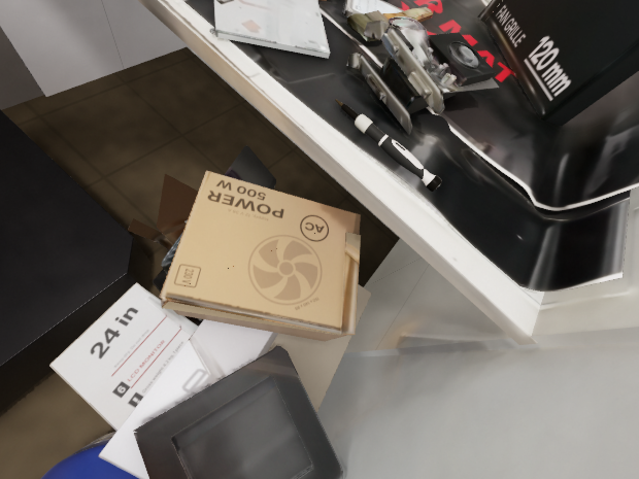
what is distance of the spot at pixel (x=58, y=468) to the camera
1) 21.8 centimetres
2) 14.5 centimetres
3) 32.7 centimetres
4) 49.0 centimetres
4) 49.0 centimetres
Tell me if the spot at pixel (x=240, y=102) is farther away than the brown cardboard box @ (x=312, y=285).
1) No
2) Yes
2) Yes
Which of these is closer to the viewer: the spot at pixel (x=473, y=30) or the metal bracket assembly @ (x=394, y=87)?
1) the spot at pixel (x=473, y=30)
2) the metal bracket assembly @ (x=394, y=87)
2) the metal bracket assembly @ (x=394, y=87)
Please tell me the depth of the black electronic component @ (x=439, y=64) as seen from the camera.
1) 50.9 centimetres
2) 32.8 centimetres
3) 79.0 centimetres
4) 21.1 centimetres
2) 32.8 centimetres
Depth-wise, the spot at pixel (x=88, y=137) or the spot at pixel (x=19, y=391): which comes first?
1) the spot at pixel (x=19, y=391)
2) the spot at pixel (x=88, y=137)
1) the spot at pixel (x=19, y=391)
Could you estimate how far the spot at pixel (x=181, y=414) is from the camera?
1) 16.7 centimetres
2) 8.4 centimetres
3) 33.3 centimetres
3) 33.3 centimetres
What distance separates the spot at pixel (x=73, y=214) from the camera?
1) 129.1 centimetres
2) 261.5 centimetres
3) 63.7 centimetres
4) 31.5 centimetres
3) 63.7 centimetres
